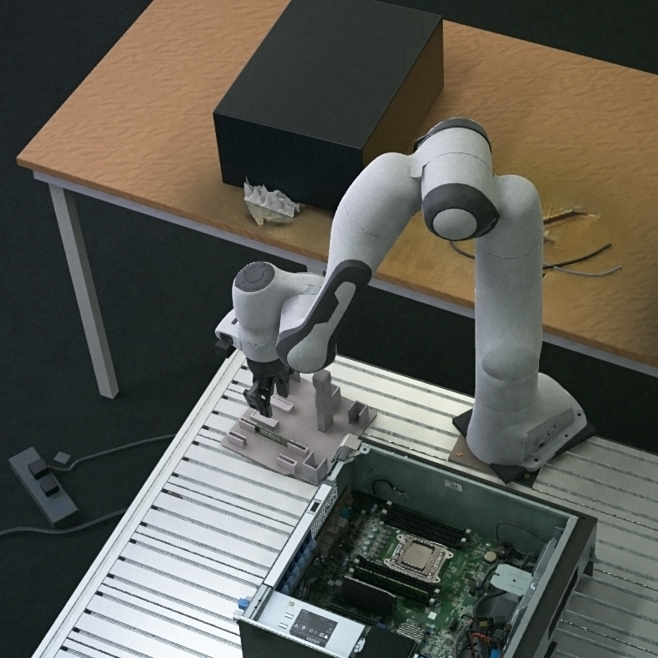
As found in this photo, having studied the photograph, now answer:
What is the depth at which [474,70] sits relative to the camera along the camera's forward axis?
12.765 feet

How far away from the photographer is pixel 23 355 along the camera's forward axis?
4.49 meters

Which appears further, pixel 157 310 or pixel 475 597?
pixel 157 310

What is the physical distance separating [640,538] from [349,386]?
628 mm

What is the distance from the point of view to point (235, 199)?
3663 millimetres

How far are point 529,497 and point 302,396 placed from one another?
0.57 m

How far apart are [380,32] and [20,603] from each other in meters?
1.52

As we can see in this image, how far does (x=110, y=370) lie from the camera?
4313 millimetres

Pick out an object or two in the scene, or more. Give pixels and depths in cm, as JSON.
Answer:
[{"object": "crumpled paper", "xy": [259, 196], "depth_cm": 364.3}, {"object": "silver cpu", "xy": [422, 554], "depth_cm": 303.6}]

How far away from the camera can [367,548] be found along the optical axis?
3063 mm

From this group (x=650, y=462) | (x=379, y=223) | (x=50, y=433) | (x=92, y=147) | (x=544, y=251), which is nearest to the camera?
(x=379, y=223)

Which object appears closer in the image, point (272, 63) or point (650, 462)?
point (650, 462)

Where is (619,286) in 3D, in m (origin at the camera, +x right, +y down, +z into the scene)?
(0.569, -0.083, 3.433)

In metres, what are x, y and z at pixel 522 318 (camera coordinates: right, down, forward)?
(0.316, -0.017, 2.864)

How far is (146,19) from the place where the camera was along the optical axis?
13.397 feet

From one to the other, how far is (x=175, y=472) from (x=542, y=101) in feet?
3.97

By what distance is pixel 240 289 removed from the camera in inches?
115.59

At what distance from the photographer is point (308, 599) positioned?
9.846 feet
